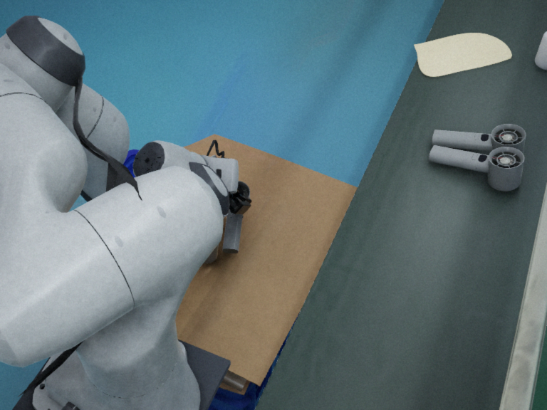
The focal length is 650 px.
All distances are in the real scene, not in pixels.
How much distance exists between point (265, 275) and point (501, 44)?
71.6 cm

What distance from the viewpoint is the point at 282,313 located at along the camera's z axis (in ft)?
4.37

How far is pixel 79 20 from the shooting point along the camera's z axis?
265.9 cm

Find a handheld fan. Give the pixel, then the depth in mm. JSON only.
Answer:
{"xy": [515, 137], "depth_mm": 1135}

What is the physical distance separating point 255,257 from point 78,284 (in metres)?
0.88

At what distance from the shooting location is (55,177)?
2.072ft

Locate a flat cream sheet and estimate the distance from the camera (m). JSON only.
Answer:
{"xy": [466, 47], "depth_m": 1.394}

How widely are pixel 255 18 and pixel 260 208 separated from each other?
4.696ft

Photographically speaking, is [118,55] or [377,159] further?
[118,55]

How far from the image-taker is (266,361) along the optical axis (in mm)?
1263

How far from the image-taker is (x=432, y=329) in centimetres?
94.9

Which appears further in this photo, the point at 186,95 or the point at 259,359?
the point at 186,95

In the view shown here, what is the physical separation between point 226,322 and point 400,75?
58.79 inches

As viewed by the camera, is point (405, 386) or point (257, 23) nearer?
point (405, 386)

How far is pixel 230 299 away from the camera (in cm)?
134.8

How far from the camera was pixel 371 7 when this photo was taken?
276.8 cm

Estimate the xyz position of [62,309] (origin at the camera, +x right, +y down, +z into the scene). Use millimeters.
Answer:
(-178, 88, 546)

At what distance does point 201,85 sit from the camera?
95.06 inches

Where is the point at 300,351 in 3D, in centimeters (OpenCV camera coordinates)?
(3.8, 21.1, 92.8)
